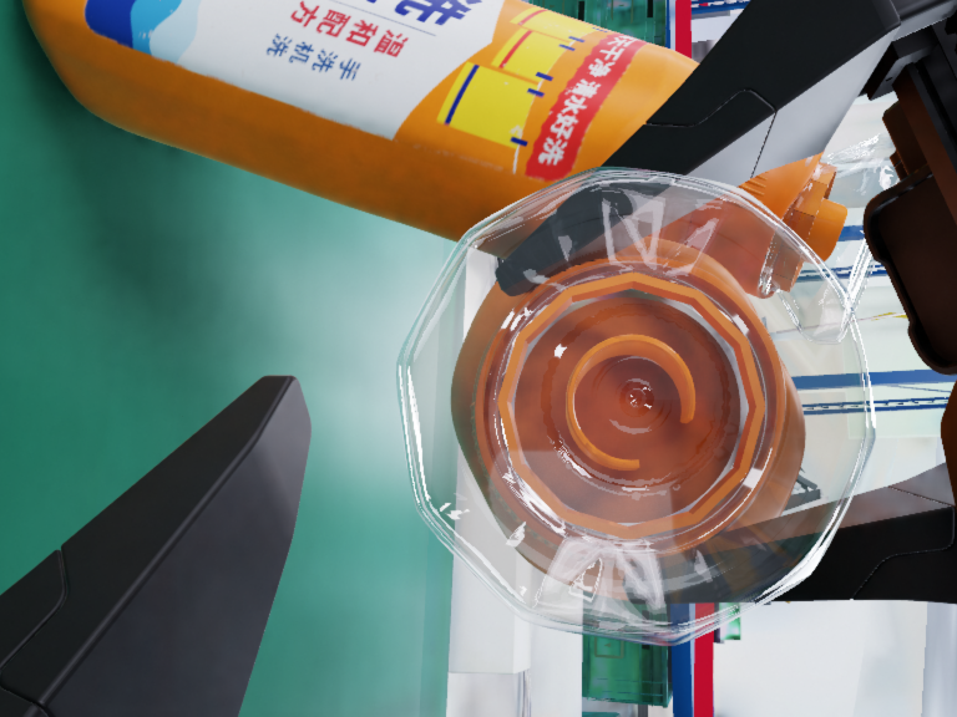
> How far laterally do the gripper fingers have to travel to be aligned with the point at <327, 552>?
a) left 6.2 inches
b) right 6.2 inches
a
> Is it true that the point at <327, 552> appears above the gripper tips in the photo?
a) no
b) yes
a
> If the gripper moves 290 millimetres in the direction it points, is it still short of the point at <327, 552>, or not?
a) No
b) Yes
a
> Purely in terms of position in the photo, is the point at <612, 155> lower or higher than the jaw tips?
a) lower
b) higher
b
